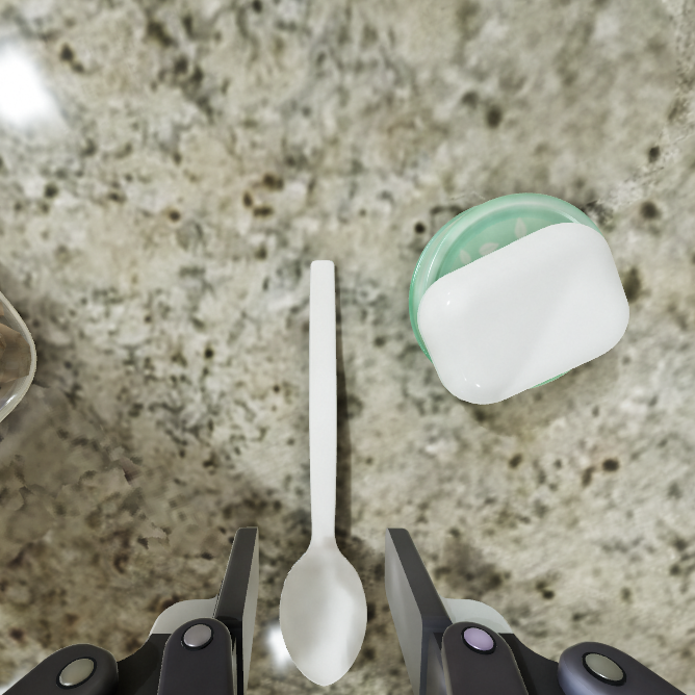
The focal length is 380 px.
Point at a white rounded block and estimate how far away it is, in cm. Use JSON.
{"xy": [538, 308], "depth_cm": 11.1}
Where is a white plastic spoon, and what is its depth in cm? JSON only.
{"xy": [313, 581], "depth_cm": 16.4}
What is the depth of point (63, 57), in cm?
13.4
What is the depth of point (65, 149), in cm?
13.9
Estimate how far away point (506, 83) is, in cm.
13.5
